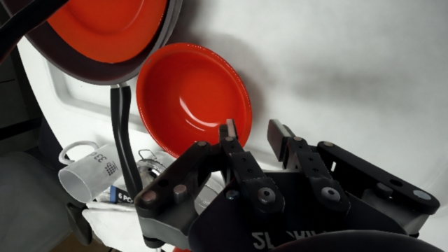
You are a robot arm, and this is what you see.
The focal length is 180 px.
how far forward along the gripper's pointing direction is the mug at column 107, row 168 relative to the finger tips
~155 mm.

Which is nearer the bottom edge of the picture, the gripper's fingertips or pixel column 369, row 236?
Pixel column 369, row 236.

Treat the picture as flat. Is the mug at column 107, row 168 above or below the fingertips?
Below.

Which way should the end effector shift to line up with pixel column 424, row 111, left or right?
Right.

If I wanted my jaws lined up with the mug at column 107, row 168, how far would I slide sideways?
Left: 253 mm.

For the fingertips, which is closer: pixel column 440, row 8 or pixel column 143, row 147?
Pixel column 440, row 8.

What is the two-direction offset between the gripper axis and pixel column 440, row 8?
Right: 173 mm, then up: 101 mm.

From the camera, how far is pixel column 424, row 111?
~201 mm.

